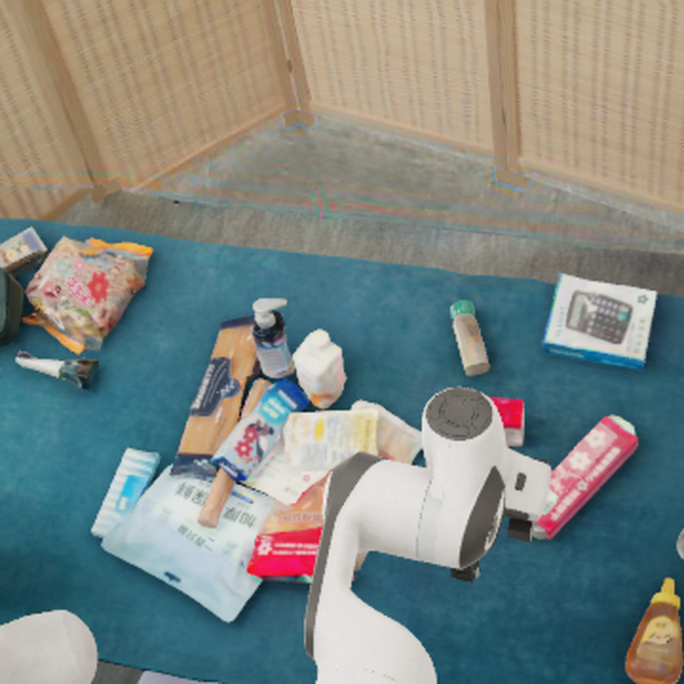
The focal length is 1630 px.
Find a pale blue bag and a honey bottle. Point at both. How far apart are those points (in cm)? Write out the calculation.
Pale blue bag: pixel (173, 553), depth ≈ 232.4 cm
Honey bottle: pixel (660, 650), depth ≈ 212.9 cm
Offset in the image plane ≈ 65.7 cm
Depth offset = 232.4 − 212.9 = 19.5 cm
Total distance = √(offset in the image plane² + depth offset²) = √(65.7² + 19.5²) = 68.5 cm
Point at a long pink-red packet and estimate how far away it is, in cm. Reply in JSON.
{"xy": [605, 449], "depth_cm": 229.6}
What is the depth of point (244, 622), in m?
2.279
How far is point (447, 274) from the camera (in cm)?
251.6
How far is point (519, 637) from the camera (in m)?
2.211
